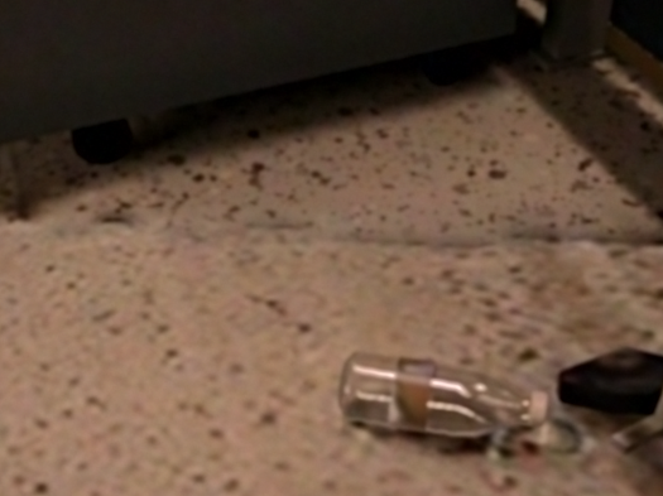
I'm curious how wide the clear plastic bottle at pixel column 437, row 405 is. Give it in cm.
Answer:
5.6 centimetres
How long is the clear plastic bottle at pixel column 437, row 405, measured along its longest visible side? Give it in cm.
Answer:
16.7 centimetres
